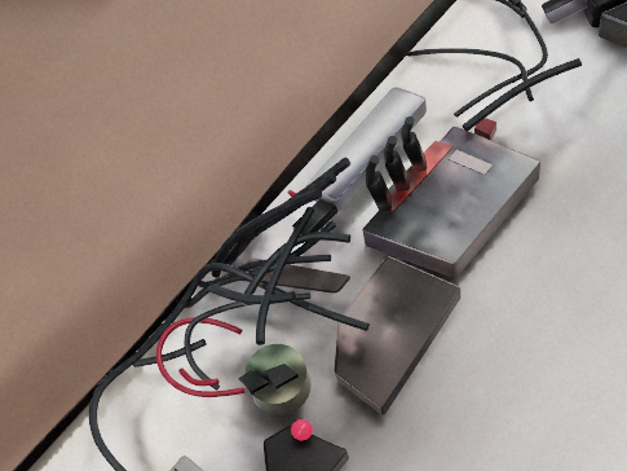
Not the pixel distance, the real one: how far is the green-grey cylinder near 278,391 from the spot at pixel 619,381? In inches, please.
7.3 inches
What's the depth to the green-grey cylinder near 278,391? In inches, please.
25.6 inches
dist the spot at pixel 573,100 to the spot at pixel 73,205? In inches, please.
12.6 inches
Tell me the distance between the camera and the spot at pixel 73,205. In inches, please.
28.7 inches
the depth at the spot at pixel 154,394? In inches, please.
26.7 inches
the depth at the spot at pixel 478,294? In inches, please.
26.9 inches
Less than 70 inches between the lens and the spot at pixel 573,100?
yes
In this photo, does the spot at pixel 159,427 lie less than 20 inches from the point the shot was taken from?
no
